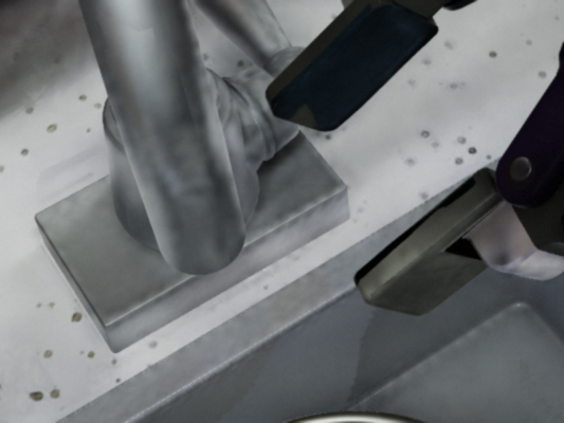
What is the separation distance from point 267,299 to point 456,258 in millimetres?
153

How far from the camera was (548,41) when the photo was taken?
0.438 metres

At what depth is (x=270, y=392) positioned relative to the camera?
40.1 cm

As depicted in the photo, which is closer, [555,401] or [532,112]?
[532,112]

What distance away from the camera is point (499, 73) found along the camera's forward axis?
17.00 inches

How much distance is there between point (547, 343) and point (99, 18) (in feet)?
0.920

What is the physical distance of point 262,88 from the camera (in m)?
0.366

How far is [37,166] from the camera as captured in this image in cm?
42.3

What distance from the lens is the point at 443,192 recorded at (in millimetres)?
404

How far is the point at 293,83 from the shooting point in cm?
26.4

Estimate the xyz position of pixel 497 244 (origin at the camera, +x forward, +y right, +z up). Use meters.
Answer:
(0.225, 0.040, -0.006)

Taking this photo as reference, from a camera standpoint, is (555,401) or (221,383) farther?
(555,401)

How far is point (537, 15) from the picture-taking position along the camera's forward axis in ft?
1.460

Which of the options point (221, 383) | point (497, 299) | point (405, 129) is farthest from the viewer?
point (497, 299)

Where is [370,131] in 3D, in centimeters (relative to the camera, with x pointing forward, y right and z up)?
(42.2, 3.1, 2.8)

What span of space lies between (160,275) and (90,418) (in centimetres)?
4.9

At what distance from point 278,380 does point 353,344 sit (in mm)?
30
